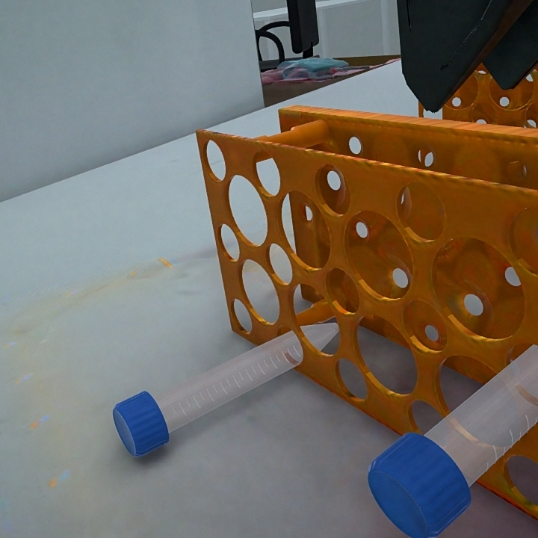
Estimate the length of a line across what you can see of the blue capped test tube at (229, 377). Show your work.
True size ≈ 1.5 cm
Endpoints: (222, 362), (238, 396)
Size in the image = √((238 − 222)² + (396 − 362)²) = 38 px
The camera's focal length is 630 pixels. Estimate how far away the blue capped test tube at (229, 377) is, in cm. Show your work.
Distance = focal length × true size ÷ size in the image = 630 × 1.5 ÷ 38 = 24.9 cm
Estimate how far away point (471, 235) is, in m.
0.167
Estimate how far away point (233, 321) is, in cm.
30.6
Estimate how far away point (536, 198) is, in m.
0.147
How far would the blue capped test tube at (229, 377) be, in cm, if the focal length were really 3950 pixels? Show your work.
Distance = focal length × true size ÷ size in the image = 3950 × 1.5 ÷ 38 = 155.9 cm
